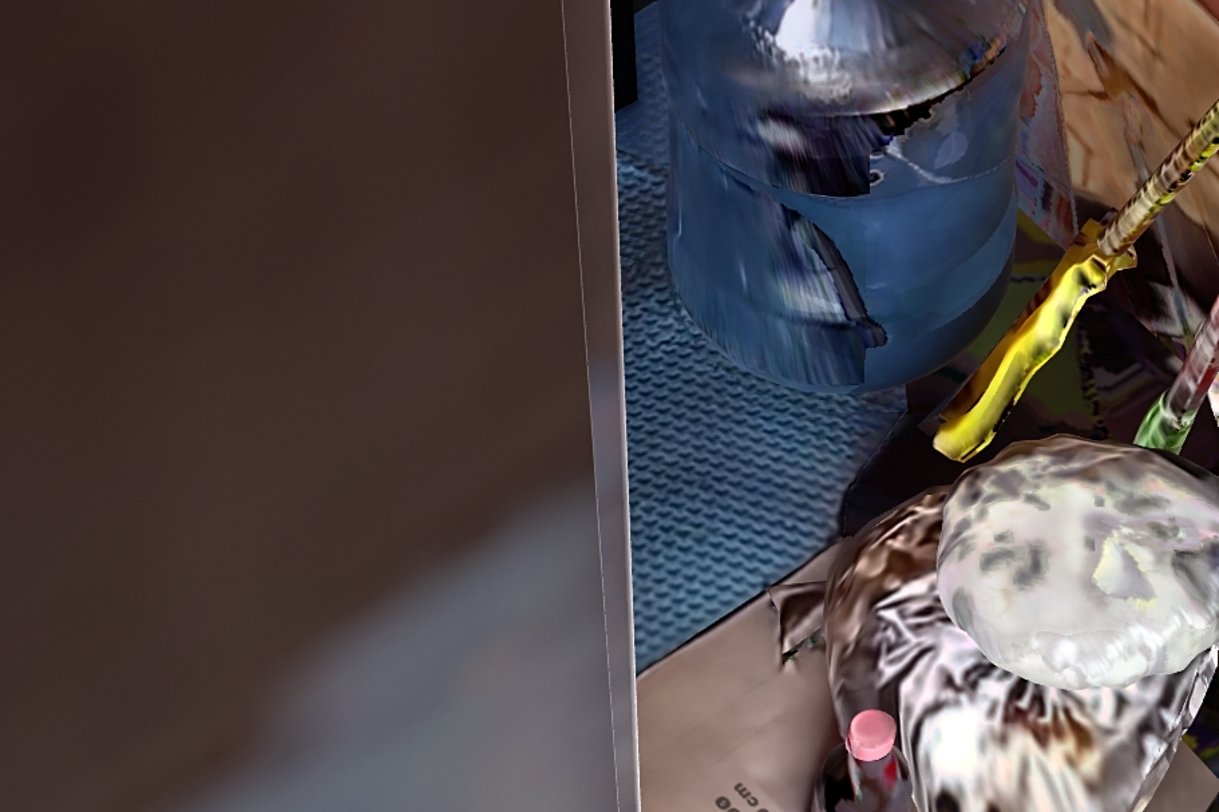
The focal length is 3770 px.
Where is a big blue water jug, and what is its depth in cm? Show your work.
Pixel: (830, 191)
Endpoints: (667, 130), (1017, 116)
Size in pixels = sqrt((1017 - 667)^2 + (130 - 116)^2) = 350 px
Real size: about 25.1 cm
Depth = focal length * real size / size in pixels = 3770 * 25.1 / 350 = 270.4 cm
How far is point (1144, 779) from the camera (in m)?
2.48
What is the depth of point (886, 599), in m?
2.58
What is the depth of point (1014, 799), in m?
2.49
